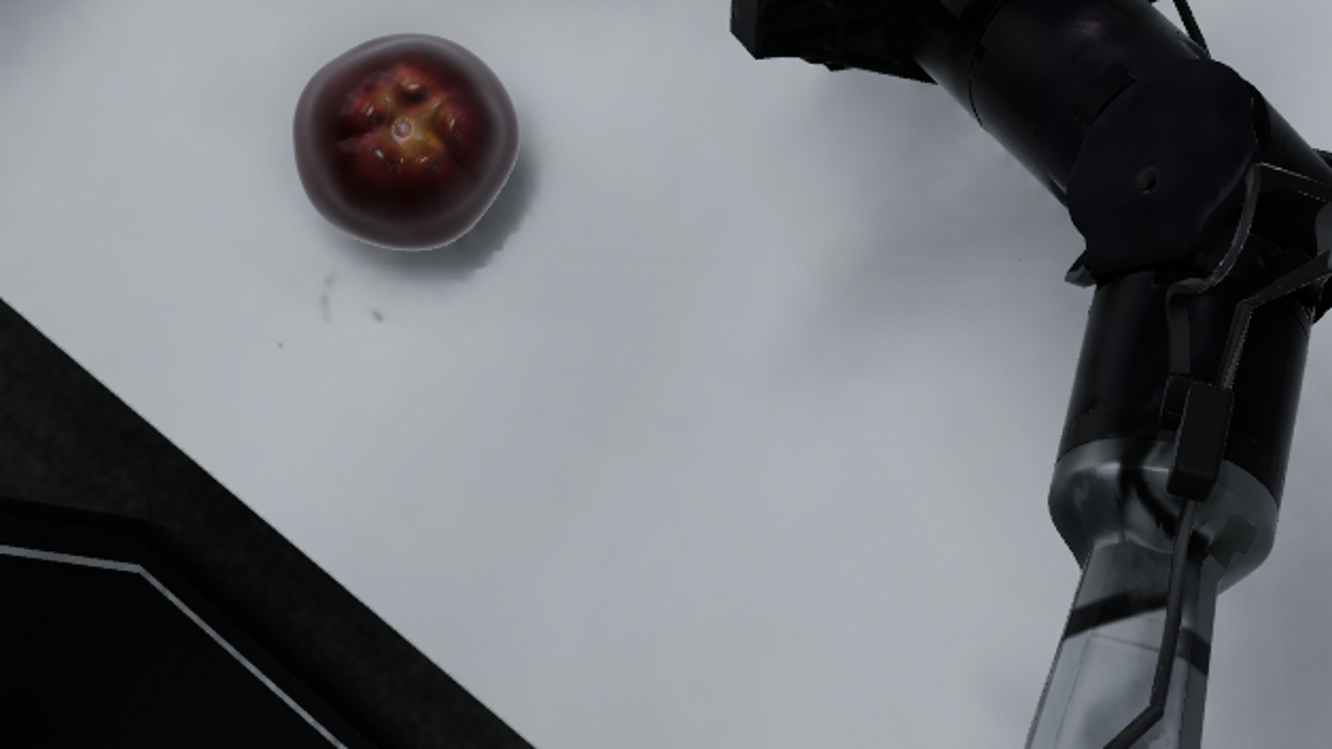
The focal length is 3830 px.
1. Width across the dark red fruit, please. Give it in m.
Measured across, the dark red fruit comes to 0.07 m.
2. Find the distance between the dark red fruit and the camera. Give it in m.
The depth of the dark red fruit is 1.24 m.
